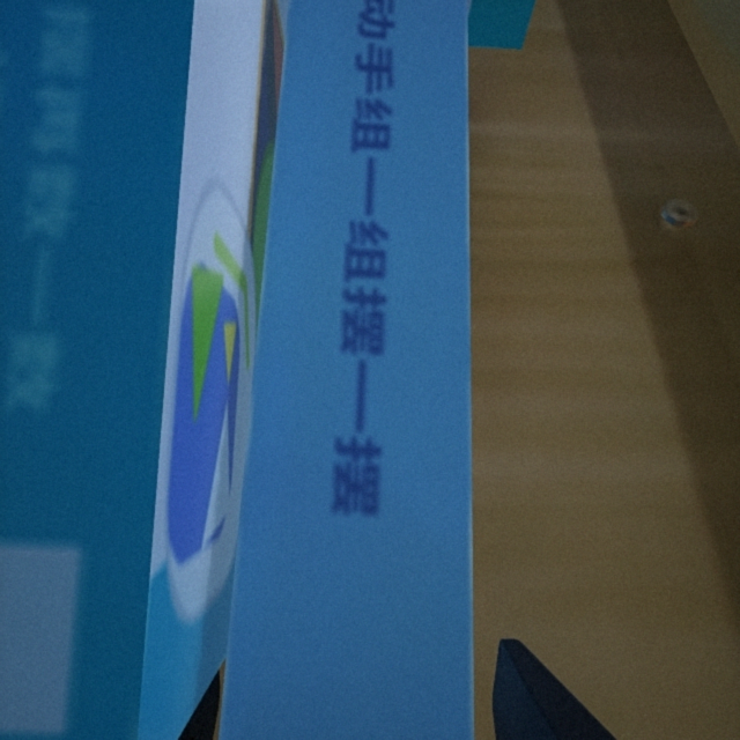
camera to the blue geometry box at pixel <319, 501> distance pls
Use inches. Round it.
3 in

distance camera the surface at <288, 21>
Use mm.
90 mm

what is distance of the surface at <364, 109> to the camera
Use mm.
86 mm

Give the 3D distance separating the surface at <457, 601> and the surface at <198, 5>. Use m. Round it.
0.06 m

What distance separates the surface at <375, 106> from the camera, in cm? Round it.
9 cm

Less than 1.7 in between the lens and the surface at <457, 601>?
No

